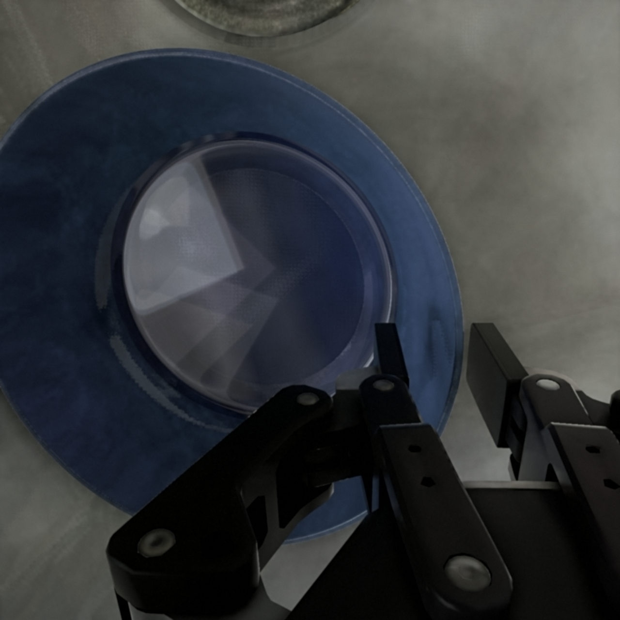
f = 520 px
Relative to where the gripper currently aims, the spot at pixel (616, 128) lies 6.6 centimeters to the right and 6.7 centimeters up.
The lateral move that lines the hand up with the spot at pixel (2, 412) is 16.7 centimeters to the left.
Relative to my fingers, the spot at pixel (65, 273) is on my left.
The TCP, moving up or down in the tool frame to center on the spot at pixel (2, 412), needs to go 4.3 centimeters down.
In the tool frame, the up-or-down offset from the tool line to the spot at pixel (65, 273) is 0.9 centimeters up.
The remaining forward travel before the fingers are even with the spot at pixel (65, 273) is 4.7 centimeters.
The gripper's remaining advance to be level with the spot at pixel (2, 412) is 2.1 centimeters.
